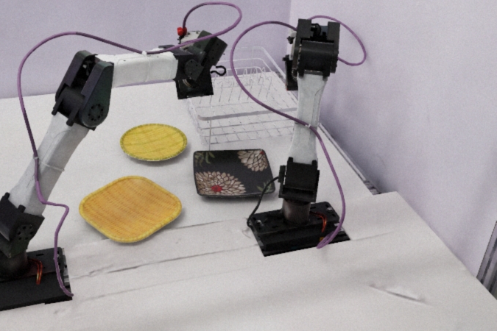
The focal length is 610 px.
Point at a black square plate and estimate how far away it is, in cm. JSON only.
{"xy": [224, 179], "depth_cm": 152.7}
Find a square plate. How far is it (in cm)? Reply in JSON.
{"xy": [116, 207], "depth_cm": 142.2}
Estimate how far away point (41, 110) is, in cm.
180.2
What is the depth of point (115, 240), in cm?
130.3
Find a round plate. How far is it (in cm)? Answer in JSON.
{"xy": [143, 138], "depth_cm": 167.3}
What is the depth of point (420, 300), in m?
1.21
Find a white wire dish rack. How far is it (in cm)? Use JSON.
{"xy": [238, 115], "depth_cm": 159.6}
